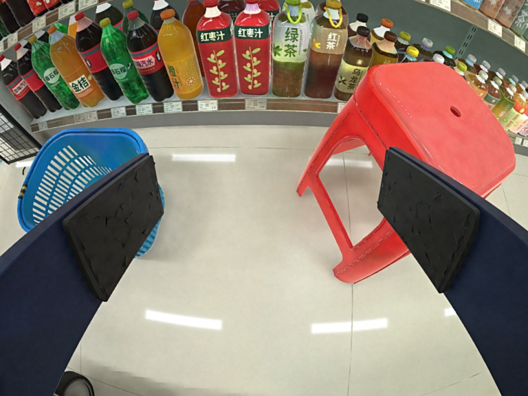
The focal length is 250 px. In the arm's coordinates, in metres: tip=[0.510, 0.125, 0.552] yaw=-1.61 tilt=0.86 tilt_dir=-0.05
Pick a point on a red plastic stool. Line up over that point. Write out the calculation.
Red plastic stool: at (411, 102)
Going straight down, the gripper lands at: (265, 284)
Offset right in the picture ≈ 0.210 m
Offset up in the picture ≈ 0.199 m
Picture right, in the arm's axes = (cos(yaw), sin(yaw)) = (cos(-1.61), sin(-1.61)) = (-0.039, -0.999)
Picture up, in the arm's axes = (-sin(yaw), cos(yaw)) = (0.999, -0.039)
Move = offset right * picture right + offset up * picture up = 0.210 * (-0.039, -0.999) + 0.199 * (0.999, -0.039) = (0.191, -0.218) m
Goal = tip + move = (0.510, 0.125) + (0.191, -0.218) = (0.701, -0.093) m
Length of the move = sqrt(0.191^2 + (-0.218)^2) = 0.290 m
Lined up before moving (within 0.02 m)? 0.290 >= 0.02, so no
